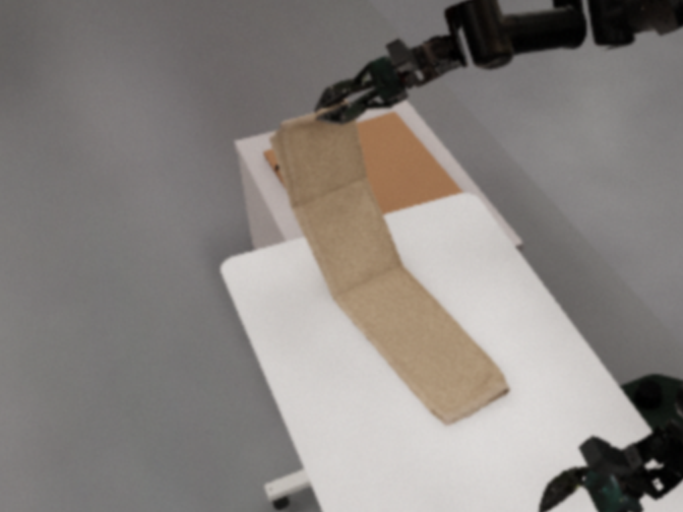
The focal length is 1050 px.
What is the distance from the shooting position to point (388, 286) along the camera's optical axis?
7.014ft

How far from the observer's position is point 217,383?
303.6 cm

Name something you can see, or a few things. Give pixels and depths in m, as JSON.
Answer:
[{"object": "folded beige towel", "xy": [412, 353], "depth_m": 1.999}]

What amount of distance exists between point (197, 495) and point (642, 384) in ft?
3.864

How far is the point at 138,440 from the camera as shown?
2901mm

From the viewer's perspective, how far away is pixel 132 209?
3.651 m

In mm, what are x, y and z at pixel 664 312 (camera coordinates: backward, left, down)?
(-3124, -973, 169)

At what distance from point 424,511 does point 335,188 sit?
709 mm

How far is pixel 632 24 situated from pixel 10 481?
1.975 m

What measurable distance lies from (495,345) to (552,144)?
1905 millimetres

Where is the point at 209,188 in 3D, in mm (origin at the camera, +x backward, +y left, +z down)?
(-3712, 461, -236)

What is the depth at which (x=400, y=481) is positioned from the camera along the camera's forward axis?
1.791 metres

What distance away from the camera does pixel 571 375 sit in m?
1.946

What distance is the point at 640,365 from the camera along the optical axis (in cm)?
297.5

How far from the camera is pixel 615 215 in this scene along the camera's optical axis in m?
3.463

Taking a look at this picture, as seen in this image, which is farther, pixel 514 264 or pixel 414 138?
pixel 414 138
